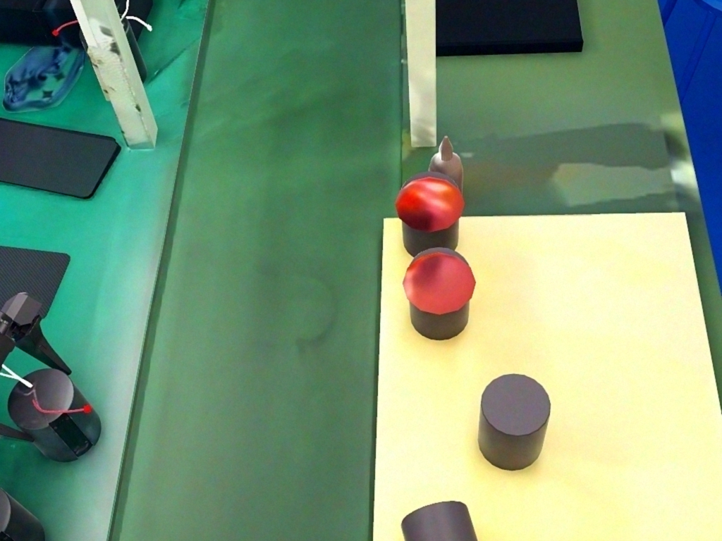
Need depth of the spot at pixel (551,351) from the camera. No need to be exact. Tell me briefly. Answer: Close to 4 ft.
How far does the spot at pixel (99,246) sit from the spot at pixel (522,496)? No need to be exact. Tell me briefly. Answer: Roughly 2 ft in a straight line.
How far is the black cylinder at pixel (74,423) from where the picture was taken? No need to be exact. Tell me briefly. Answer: Roughly 3 ft from the viewpoint.
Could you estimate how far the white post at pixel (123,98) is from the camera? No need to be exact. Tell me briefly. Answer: Roughly 4 ft from the viewpoint.
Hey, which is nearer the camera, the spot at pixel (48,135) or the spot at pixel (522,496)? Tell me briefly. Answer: Pretty sure it's the spot at pixel (522,496).
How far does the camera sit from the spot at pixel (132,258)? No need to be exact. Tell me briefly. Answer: 4 ft, roughly.
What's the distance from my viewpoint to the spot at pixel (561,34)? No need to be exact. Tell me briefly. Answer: The depth is 5 ft.
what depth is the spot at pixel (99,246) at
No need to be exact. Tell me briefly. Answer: Around 4 ft.
